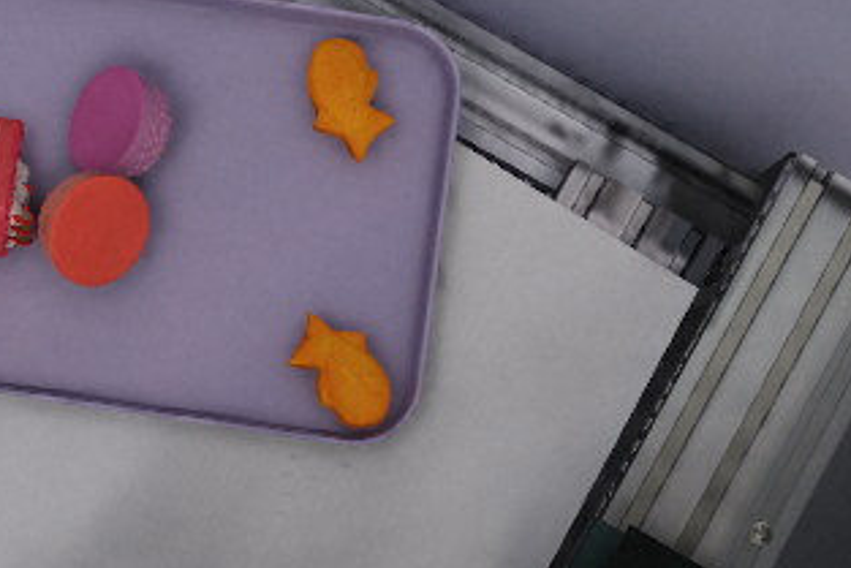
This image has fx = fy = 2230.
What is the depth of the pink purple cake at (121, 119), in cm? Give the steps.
True size ≈ 5.4 cm
Edges: (112, 173), (130, 68)
Size in the image = √((130 − 112)² + (173 − 68)²) = 107 px
Depth = focal length × true size / size in the image = 2230 × 5.4 / 107 = 112.5 cm
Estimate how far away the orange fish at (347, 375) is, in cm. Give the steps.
True size ≈ 5.3 cm
Edges: (294, 353), (391, 394)
Size in the image = √((391 − 294)² + (394 − 353)²) = 105 px
Depth = focal length × true size / size in the image = 2230 × 5.3 / 105 = 112.6 cm
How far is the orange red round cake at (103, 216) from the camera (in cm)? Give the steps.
True size ≈ 5.8 cm
Edges: (54, 266), (135, 185)
Size in the image = √((135 − 54)² + (266 − 185)²) = 115 px
Depth = focal length × true size / size in the image = 2230 × 5.8 / 115 = 112.5 cm
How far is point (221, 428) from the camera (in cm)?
113.3
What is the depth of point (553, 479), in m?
1.142
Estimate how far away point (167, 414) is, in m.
1.114
